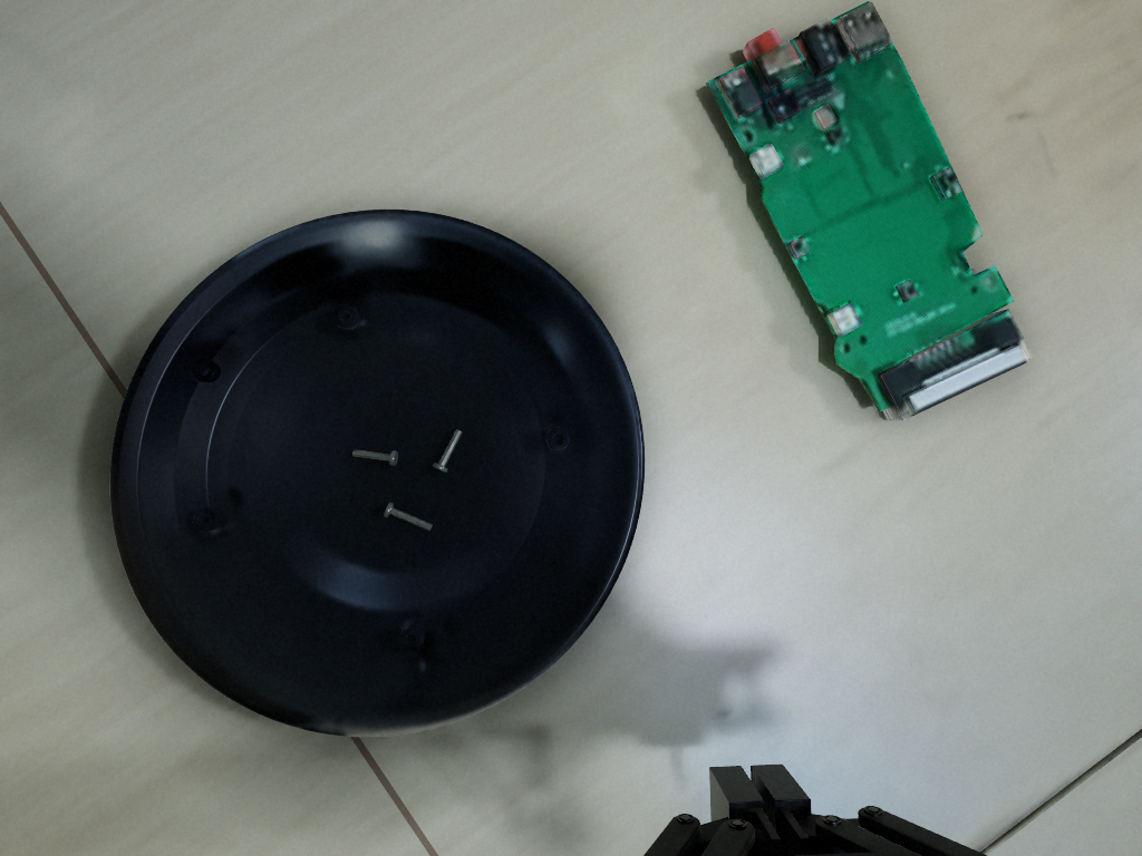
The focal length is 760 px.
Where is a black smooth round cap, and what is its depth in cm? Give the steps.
Position in the image: (483, 347)
Edge pixels: (110, 473), (644, 473)
Size in pixels = 644 - 110 = 534 px
True size ≈ 15.0 cm
Distance from the camera = focal length × true size / size in pixels = 760 × 15.0 / 534 = 21.3 cm
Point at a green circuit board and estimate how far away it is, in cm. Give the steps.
Position in the image: (829, 205)
Edge pixels: (790, 40), (954, 396)
Size in pixels = √((954 - 790)² + (396 - 40)²) = 392 px
True size ≈ 11.7 cm
Distance from the camera = focal length × true size / size in pixels = 760 × 11.7 / 392 = 22.7 cm
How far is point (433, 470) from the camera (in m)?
0.23
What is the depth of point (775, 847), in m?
0.15
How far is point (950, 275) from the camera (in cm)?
23.1
